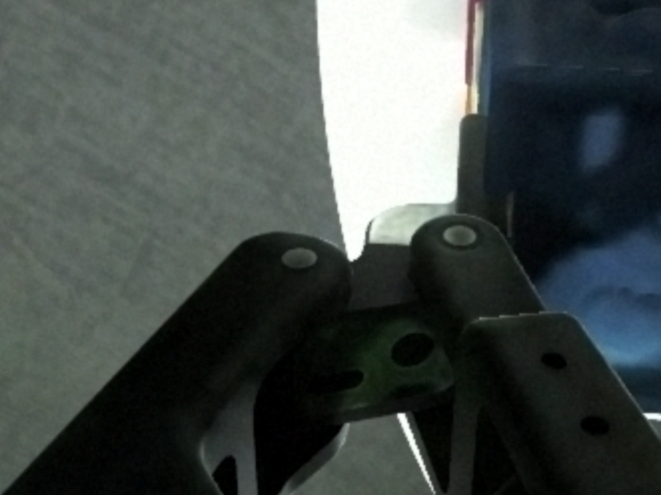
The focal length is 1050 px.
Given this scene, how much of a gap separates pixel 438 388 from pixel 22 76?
3.688 feet

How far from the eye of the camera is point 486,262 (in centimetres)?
11.9

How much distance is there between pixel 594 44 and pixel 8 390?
4.470 feet

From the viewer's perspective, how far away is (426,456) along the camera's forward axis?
12.6 cm

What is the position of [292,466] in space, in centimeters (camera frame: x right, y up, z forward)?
(-0.4, -2.5, 12.4)

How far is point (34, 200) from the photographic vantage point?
125.8 centimetres

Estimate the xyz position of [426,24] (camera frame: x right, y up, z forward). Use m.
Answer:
(0.029, 0.068, 0.313)

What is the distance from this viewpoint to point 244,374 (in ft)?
0.343

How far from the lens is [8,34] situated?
115.1 centimetres

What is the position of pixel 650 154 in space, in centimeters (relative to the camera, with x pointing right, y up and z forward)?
(4.2, 1.2, 13.5)

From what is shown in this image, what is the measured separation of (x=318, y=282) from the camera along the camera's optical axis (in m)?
0.117

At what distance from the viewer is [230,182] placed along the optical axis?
121.0 centimetres

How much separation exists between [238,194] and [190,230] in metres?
0.079

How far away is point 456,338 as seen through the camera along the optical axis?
10.8 cm

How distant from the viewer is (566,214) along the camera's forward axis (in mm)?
142
